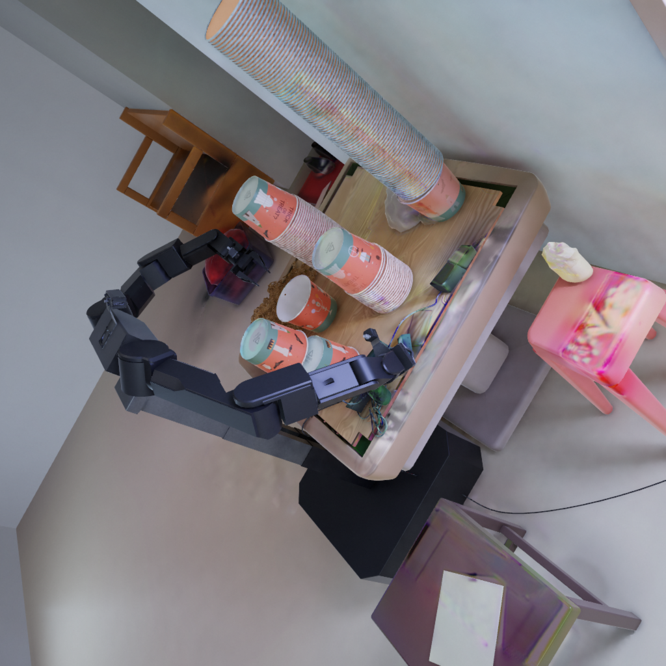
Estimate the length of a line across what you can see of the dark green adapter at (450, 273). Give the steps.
Real span ~ 14.6 cm
Edge pixels: (438, 290), (472, 246)
Span in the image = sqrt((472 - 438)**2 + (290 - 246)**2) = 56 px
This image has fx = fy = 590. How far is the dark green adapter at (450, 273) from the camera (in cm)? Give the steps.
Depth = focal length * real span / span in the image = 590 * 14.6 / 56 = 153.8 cm
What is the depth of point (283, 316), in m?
1.923
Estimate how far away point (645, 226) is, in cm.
161.1
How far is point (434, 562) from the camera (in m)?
1.668
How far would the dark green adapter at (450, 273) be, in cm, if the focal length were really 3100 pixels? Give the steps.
Depth = focal length * real span / span in the image = 3100 * 14.6 / 56 = 808.2 cm
